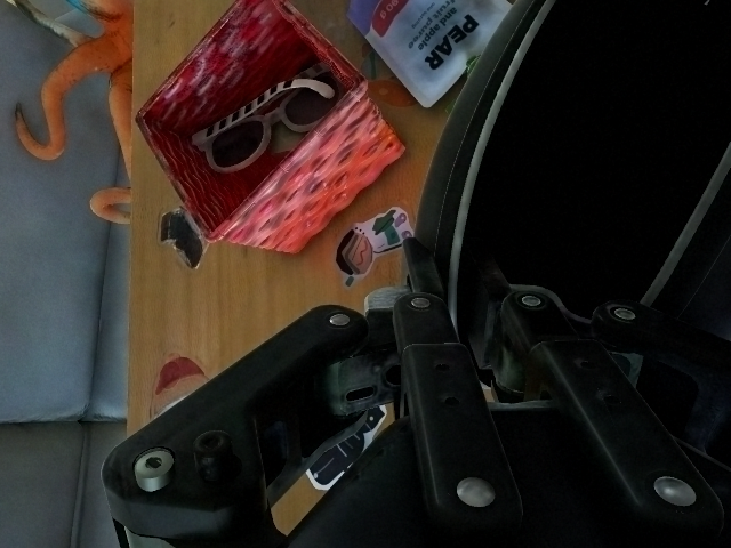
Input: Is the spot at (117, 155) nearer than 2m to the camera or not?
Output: Yes.
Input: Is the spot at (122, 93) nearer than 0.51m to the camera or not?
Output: No.
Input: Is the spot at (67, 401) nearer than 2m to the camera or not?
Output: Yes.
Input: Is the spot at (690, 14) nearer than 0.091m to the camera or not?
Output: No.
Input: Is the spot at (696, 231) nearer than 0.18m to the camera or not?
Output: Yes.
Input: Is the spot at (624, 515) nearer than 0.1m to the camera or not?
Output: Yes.
